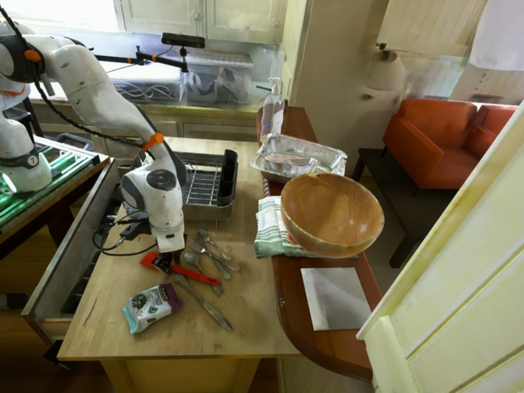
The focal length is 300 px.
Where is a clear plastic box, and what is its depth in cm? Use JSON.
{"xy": [213, 86], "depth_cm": 184.4}
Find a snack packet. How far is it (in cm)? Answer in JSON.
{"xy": [165, 296], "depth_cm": 82.5}
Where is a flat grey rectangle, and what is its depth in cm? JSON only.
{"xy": [343, 286], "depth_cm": 76.7}
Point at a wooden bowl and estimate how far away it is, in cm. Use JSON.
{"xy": [344, 205], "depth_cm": 92.2}
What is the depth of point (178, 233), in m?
0.777
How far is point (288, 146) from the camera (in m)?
1.205
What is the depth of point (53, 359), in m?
1.418
